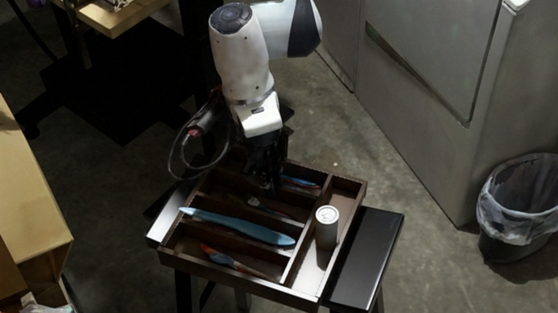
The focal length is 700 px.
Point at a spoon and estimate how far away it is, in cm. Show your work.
Pixel: (217, 259)
Edges: (210, 254), (277, 279)
Size in pixels = sqrt((277 - 210)^2 + (279 - 254)^2) = 72 px
Real size ≈ 13.2 cm
Distance from the camera = focal length * real size / size in pixels = 700 * 13.2 / 72 = 128.3 cm
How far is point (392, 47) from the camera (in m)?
2.129
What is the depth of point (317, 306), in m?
1.214
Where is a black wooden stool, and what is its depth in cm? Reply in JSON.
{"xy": [364, 237], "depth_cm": 133.5}
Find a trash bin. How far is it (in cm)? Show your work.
Pixel: (529, 205)
Edges: (530, 153), (530, 253)
Size in pixels = 253 - 153 = 100 px
Real size ≈ 31.0 cm
Distance from the camera = focal length * real size / size in pixels = 700 * 31.0 / 100 = 217.0 cm
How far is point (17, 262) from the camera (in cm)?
111.6
